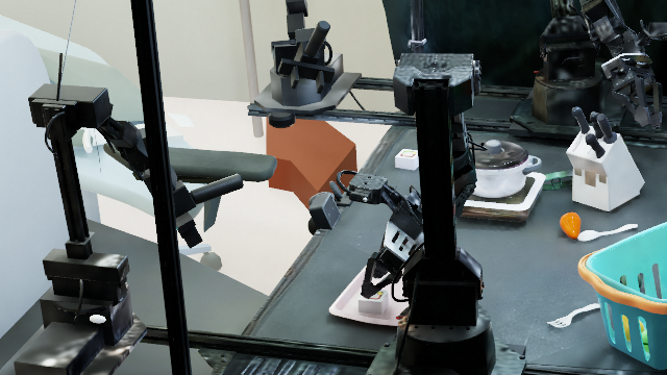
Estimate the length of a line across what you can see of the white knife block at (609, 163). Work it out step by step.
Real size ≈ 10.8 cm
Edges: (572, 183), (630, 153)
Size in pixels = √((630 - 572)² + (183 - 153)²) = 65 px
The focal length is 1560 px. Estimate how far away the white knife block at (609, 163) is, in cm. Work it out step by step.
Distance = focal length × real size / size in pixels = 1560 × 10.8 / 65 = 259.2 cm
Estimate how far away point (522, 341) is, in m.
2.21
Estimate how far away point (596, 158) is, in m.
2.52
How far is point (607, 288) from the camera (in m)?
2.07
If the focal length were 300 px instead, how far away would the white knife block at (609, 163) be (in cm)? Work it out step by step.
Distance = focal length × real size / size in pixels = 300 × 10.8 / 65 = 49.8 cm
